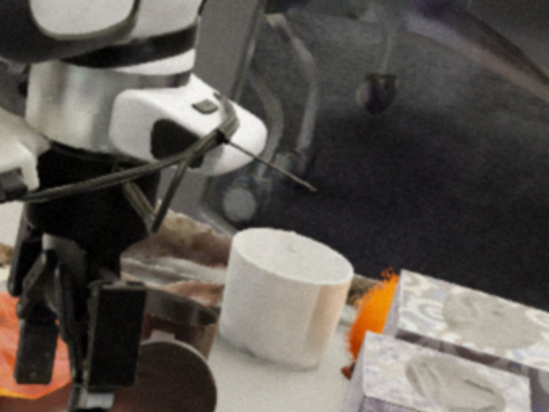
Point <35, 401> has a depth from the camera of 2.1 metres.
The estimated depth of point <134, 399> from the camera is 2.1 metres.
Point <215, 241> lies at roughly 2.4 metres from the camera.
